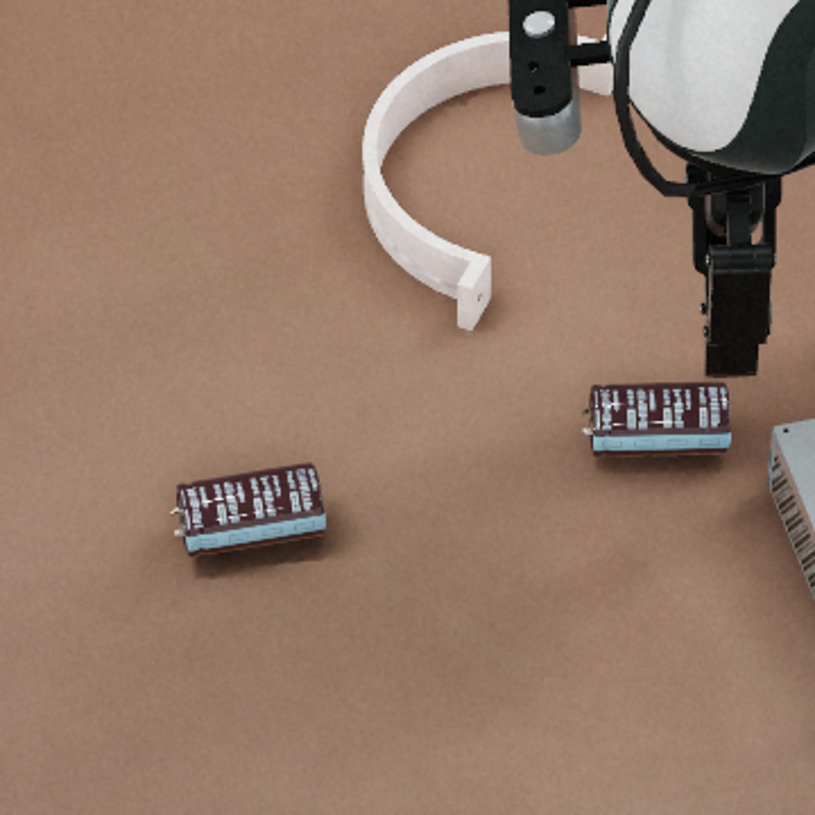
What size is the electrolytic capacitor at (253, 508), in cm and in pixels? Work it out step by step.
True size ~ 6.4 cm
Opposite edges: (178, 521), (321, 497)
Size in the image = sqrt((321 - 178)**2 + (521 - 497)**2) = 145 px
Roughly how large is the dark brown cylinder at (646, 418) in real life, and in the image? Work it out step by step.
True size ~ 6.3 cm
Opposite edges: (588, 420), (730, 417)
Size in the image = sqrt((730 - 588)**2 + (420 - 417)**2) = 142 px
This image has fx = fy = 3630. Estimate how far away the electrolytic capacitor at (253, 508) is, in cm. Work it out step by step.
Depth = focal length * true size / size in the image = 3630 * 6.4 / 145 = 160.2 cm
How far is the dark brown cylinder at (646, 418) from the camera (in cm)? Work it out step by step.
Depth = focal length * true size / size in the image = 3630 * 6.3 / 142 = 161.0 cm
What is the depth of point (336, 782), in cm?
150.7
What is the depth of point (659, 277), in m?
1.70
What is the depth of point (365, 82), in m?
1.78
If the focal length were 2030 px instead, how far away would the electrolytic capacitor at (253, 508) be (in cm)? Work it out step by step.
Depth = focal length * true size / size in the image = 2030 * 6.4 / 145 = 89.6 cm
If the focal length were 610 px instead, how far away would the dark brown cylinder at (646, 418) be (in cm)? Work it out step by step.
Depth = focal length * true size / size in the image = 610 * 6.3 / 142 = 27.1 cm
